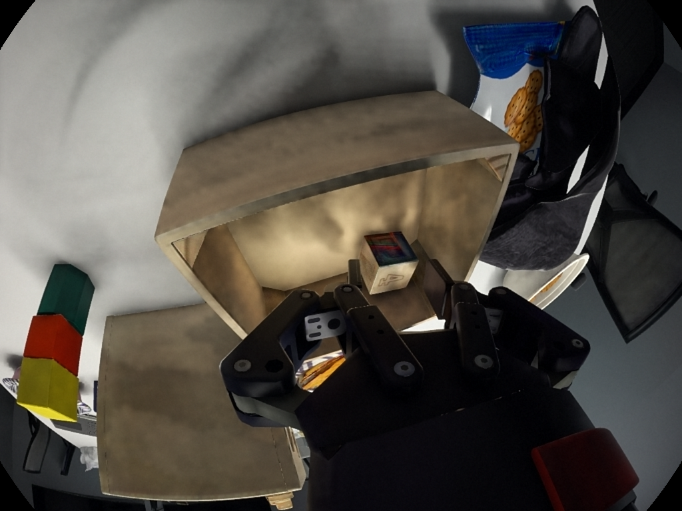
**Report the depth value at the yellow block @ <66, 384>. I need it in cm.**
approximately 8.6 cm

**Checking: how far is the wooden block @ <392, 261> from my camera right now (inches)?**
approximately 6.7 in

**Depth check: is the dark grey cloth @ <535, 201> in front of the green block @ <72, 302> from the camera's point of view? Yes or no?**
no

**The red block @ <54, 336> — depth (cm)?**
approximately 8.8 cm

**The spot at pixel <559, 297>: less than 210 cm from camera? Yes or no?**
yes

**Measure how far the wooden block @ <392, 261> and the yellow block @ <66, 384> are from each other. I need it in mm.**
approximately 216 mm

